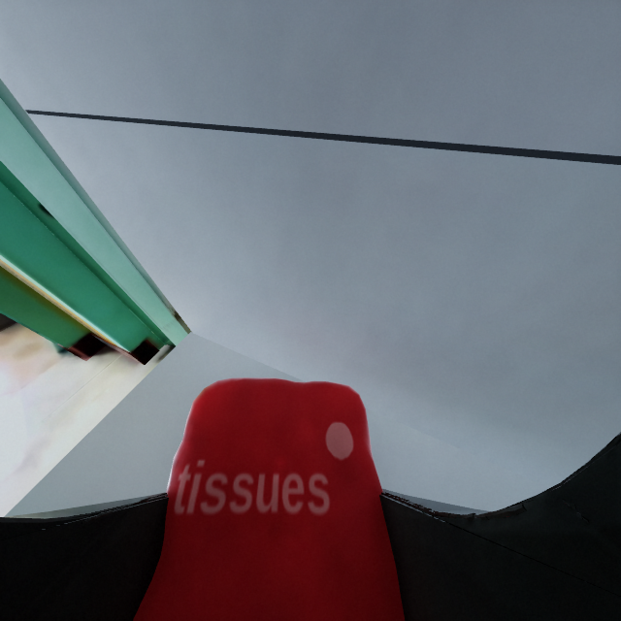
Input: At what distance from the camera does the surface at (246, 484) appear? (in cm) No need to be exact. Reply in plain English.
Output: The surface at (246, 484) sits 6 cm from the camera.
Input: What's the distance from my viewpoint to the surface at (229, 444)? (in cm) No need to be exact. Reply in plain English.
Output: From the viewpoint of this photo, the surface at (229, 444) is 7 cm away.
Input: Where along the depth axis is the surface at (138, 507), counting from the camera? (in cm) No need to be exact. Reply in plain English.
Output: From the viewpoint of this photo, the surface at (138, 507) is 5 cm away.
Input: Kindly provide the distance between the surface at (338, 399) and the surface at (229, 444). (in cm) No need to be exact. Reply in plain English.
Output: The surface at (338, 399) and the surface at (229, 444) sit about 4 cm from each other.
